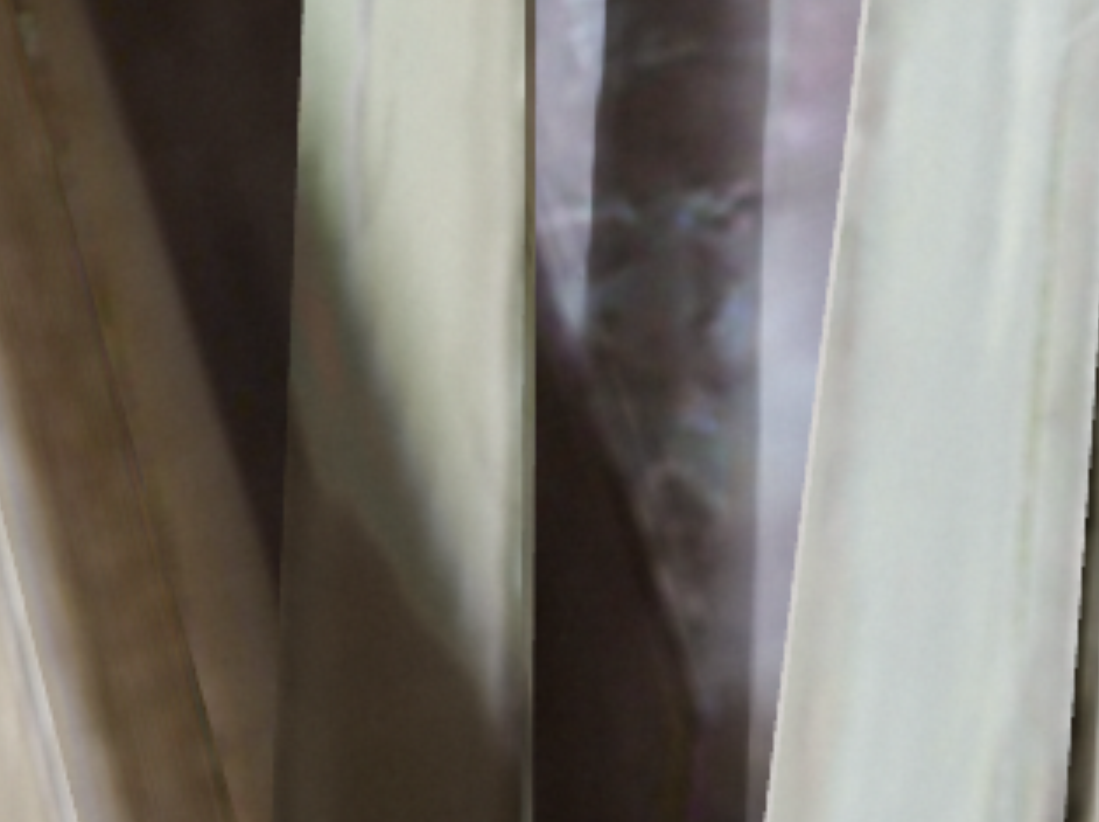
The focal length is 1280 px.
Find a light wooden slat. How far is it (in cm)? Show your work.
Position in the image: (439, 606)
Edges: (287, 433), (534, 434)
Apparent span = sqrt((534 - 287)**2 + (434 - 433)**2) = 247 px
Real span ~ 2.7 cm
Depth = focal length * real span / apparent span = 1280 * 2.7 / 247 = 14.0 cm
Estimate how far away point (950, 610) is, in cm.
14.8
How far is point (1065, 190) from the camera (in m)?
0.15
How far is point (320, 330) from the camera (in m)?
0.14
